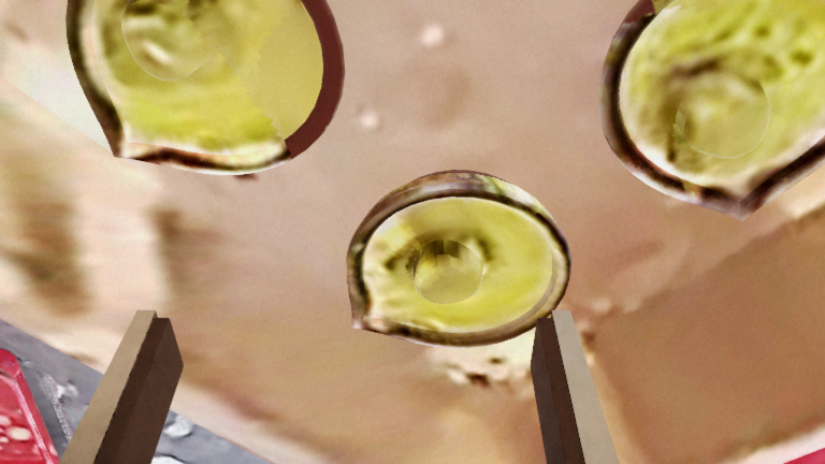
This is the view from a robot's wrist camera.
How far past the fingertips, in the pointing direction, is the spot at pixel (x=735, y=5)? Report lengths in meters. 0.061 meters.
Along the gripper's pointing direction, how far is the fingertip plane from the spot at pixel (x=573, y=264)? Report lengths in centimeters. 8.9 centimeters.
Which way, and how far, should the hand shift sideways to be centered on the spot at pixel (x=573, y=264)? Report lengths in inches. 2.7 inches right.
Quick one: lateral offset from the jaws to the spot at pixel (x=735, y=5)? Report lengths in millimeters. 87 millimeters right.
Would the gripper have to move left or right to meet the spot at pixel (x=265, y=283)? Left.
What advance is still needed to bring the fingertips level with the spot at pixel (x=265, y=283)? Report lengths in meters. 0.087 meters.
